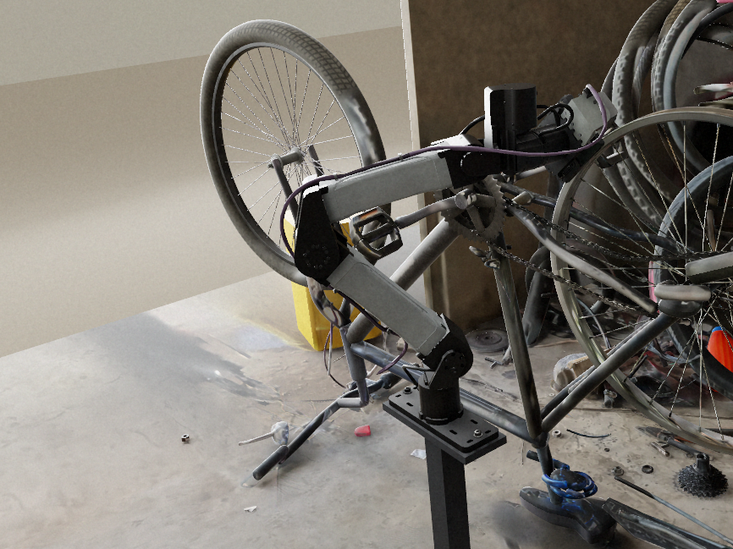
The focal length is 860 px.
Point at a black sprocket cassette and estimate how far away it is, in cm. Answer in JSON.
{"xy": [698, 478], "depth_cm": 182.0}
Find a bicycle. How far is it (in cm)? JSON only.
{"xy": [591, 514], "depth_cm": 170.1}
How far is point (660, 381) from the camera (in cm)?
219.3
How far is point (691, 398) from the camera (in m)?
2.180
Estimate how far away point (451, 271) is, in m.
2.578
